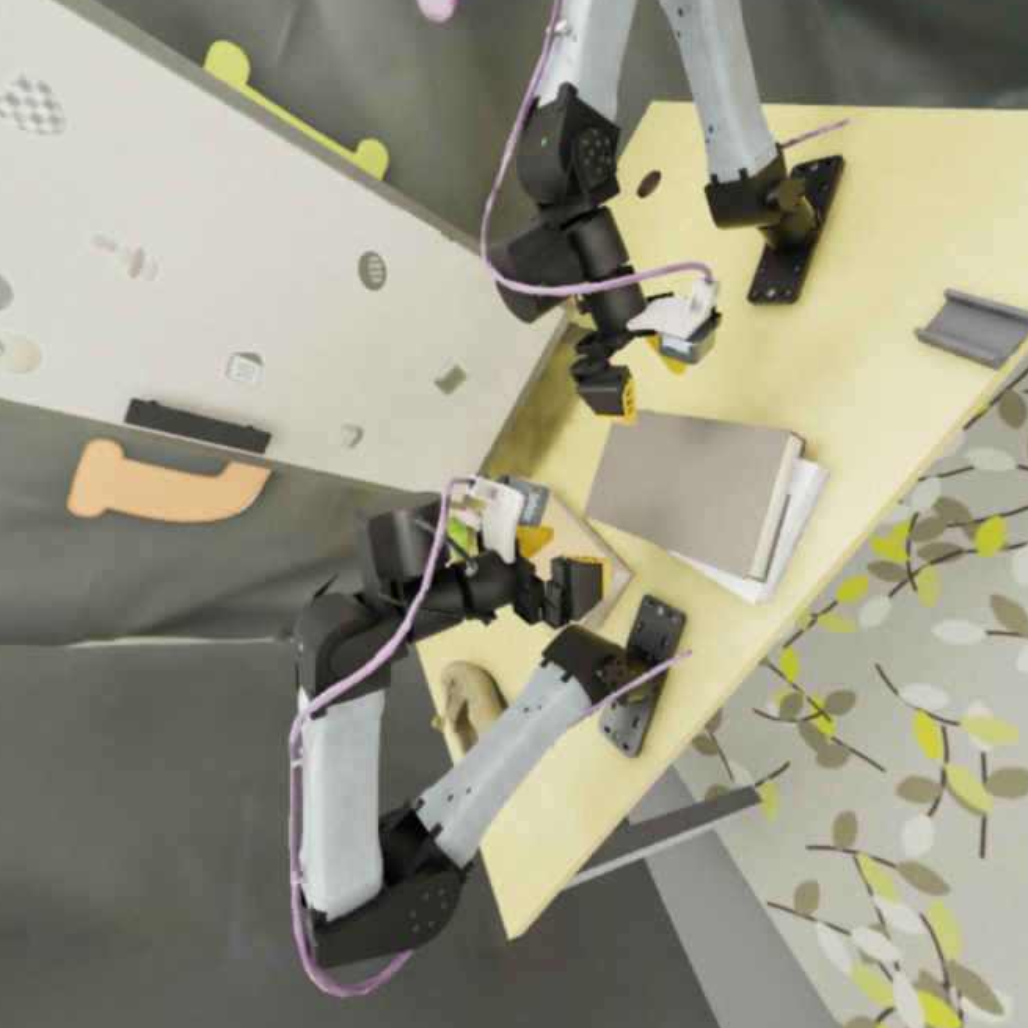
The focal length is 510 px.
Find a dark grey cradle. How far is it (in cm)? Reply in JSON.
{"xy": [962, 324], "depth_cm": 50.5}
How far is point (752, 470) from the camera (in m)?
0.56
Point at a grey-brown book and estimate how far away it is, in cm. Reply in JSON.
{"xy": [686, 493], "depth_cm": 61.0}
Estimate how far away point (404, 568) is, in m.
0.42
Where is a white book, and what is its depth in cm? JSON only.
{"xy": [807, 474], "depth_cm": 55.2}
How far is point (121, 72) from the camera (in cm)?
45.6
